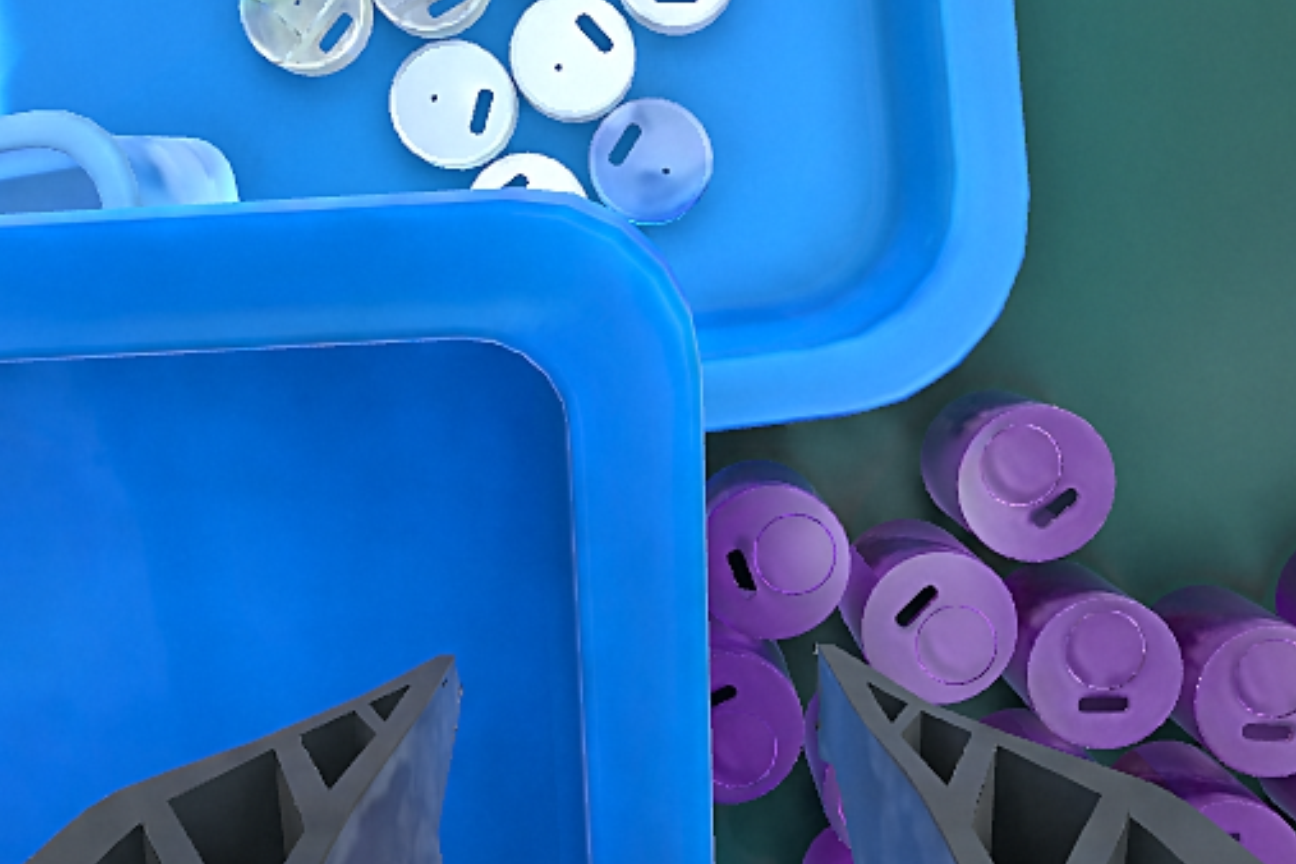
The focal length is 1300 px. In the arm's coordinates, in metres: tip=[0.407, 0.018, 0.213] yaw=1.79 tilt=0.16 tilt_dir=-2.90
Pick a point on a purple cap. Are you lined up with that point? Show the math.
Purple cap: at (1021, 489)
Spot straight below the gripper: (641, 489)
Error right in the image ≈ 0.065 m
Error up in the image ≈ 0.004 m
Image right, in the arm's axes = (cos(yaw), sin(yaw)) = (cos(1.79), sin(1.79)) = (-0.217, 0.976)
Image up, in the arm's axes = (-sin(yaw), cos(yaw)) = (-0.976, -0.217)
Move = error right · image right + error up · image up = 0.065 · (-0.217, 0.976) + 0.004 · (-0.976, -0.217) = (-0.018, 0.063) m
Target = tip + move = (0.407, 0.018) + (-0.018, 0.063) = (0.389, 0.081) m
Length of the move = √((-0.018)² + 0.063²) = 0.066 m
Lined up (within 0.02 m)? 0.066 ≥ 0.02, so no
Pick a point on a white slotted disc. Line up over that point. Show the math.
White slotted disc: at (466, 72)
Spot straight below the gripper: (641, 489)
Error right in the image ≈ -0.031 m
Error up in the image ≈ 0.079 m
Image right, in the arm's axes = (cos(yaw), sin(yaw)) = (cos(1.79), sin(1.79)) = (-0.217, 0.976)
Image up, in the arm's axes = (-sin(yaw), cos(yaw)) = (-0.976, -0.217)
Move = error right · image right + error up · image up = -0.031 · (-0.217, 0.976) + 0.079 · (-0.976, -0.217) = (-0.070, -0.047) m
Target = tip + move = (0.407, 0.018) + (-0.070, -0.047) = (0.337, -0.029) m
Length of the move = √((-0.070)² + (-0.047)²) = 0.084 m
Lined up before moving (within 0.02 m)? 0.084 ≥ 0.02, so no
